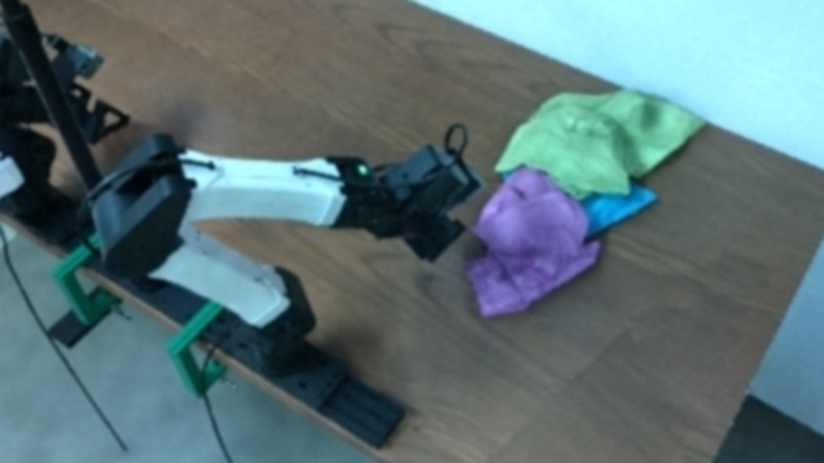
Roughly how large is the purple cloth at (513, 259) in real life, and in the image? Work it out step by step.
True size ≈ 19.8 cm
Endpoints: (471, 281), (589, 222)
Size in the image = sqrt((589 - 471)^2 + (281 - 222)^2) = 132 px
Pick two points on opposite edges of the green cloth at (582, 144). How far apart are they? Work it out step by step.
True size ≈ 30.7 cm
Endpoints: (506, 150), (686, 138)
Size in the image = sqrt((686 - 506)^2 + (150 - 138)^2) = 180 px
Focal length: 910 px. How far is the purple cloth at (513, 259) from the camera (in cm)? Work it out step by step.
Depth = focal length * true size / size in the image = 910 * 19.8 / 132 = 136.5 cm
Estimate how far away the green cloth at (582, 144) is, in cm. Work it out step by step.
Depth = focal length * true size / size in the image = 910 * 30.7 / 180 = 155.2 cm
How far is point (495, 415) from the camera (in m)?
1.201
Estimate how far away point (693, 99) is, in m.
1.581
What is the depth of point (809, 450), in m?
1.958
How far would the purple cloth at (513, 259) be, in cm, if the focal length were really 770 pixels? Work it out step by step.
Depth = focal length * true size / size in the image = 770 * 19.8 / 132 = 115.5 cm
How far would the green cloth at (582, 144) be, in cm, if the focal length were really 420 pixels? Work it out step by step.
Depth = focal length * true size / size in the image = 420 * 30.7 / 180 = 71.6 cm
